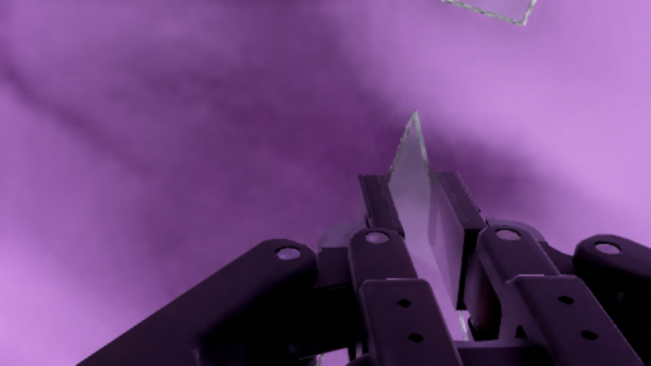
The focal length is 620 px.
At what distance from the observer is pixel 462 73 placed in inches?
7.53

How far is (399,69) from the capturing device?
19.0cm

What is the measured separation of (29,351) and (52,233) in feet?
0.152

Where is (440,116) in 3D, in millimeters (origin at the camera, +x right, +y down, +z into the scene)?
(36, -21, 195)

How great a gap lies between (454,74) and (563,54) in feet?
0.112

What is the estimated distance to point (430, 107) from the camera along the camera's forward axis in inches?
7.65

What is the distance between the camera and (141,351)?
0.305 feet

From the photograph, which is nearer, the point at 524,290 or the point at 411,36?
the point at 524,290

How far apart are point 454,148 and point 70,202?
124mm

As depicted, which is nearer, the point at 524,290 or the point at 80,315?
the point at 524,290

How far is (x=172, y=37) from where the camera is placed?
183 millimetres

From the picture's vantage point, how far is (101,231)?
0.202 m

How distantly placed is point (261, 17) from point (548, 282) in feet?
0.382

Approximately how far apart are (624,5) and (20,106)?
0.184m

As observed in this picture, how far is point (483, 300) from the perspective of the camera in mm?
131

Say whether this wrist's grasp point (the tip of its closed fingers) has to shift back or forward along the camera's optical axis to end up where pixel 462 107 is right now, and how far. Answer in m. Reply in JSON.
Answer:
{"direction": "forward", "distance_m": 0.021}

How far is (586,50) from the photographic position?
0.191 meters

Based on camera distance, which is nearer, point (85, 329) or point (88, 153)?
point (88, 153)

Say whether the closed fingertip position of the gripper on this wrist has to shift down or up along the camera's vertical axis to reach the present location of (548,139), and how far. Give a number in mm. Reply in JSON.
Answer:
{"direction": "up", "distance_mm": 21}

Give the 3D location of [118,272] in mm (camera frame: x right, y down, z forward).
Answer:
(-69, 30, 207)

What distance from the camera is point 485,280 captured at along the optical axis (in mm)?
130

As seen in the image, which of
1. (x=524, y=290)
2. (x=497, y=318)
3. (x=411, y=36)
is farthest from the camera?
(x=411, y=36)

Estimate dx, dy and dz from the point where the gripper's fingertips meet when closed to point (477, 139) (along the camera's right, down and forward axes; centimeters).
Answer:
(2.6, -2.1, 2.4)

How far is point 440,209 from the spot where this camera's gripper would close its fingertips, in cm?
1.5

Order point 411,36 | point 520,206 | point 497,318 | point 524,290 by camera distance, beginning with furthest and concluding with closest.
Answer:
point 520,206
point 411,36
point 497,318
point 524,290

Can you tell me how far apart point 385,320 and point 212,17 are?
119 millimetres

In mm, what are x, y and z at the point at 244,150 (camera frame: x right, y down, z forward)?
(-25, -10, 196)
